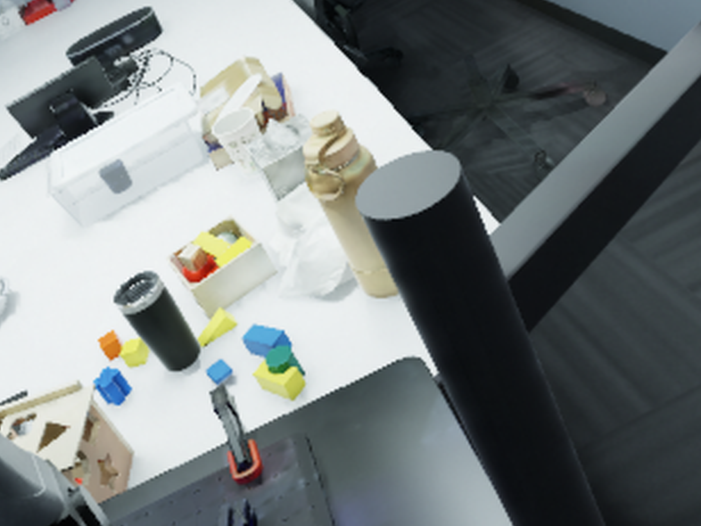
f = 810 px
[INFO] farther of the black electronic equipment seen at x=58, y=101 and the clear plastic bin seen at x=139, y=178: the black electronic equipment
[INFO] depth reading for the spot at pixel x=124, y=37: 2.50 m
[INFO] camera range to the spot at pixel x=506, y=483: 0.30 m
